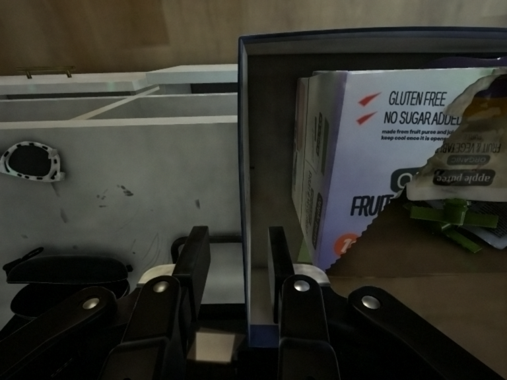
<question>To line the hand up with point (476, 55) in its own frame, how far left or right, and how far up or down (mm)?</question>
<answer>right by 181; up by 100</answer>
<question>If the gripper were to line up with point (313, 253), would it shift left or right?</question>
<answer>right</answer>
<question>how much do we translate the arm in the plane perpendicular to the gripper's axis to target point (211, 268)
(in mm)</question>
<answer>left by 59; down by 178</answer>
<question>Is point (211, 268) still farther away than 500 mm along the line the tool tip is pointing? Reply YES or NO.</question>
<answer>NO</answer>
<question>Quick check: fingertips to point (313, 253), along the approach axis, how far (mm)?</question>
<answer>50</answer>
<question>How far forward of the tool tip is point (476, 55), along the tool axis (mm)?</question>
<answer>108</answer>
